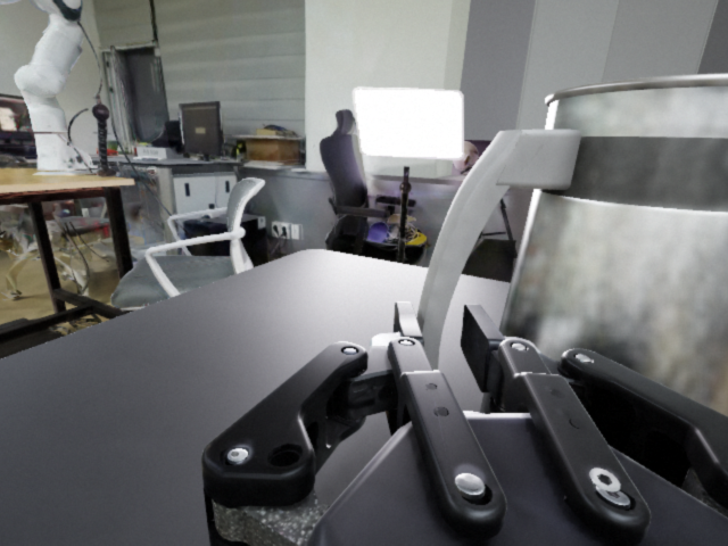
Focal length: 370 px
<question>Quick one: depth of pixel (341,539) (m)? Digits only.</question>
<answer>0.064</answer>
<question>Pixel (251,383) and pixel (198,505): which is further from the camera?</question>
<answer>pixel (251,383)</answer>
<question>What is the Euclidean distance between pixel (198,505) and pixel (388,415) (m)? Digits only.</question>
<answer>0.173</answer>
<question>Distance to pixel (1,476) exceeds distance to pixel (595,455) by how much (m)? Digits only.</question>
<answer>0.163</answer>
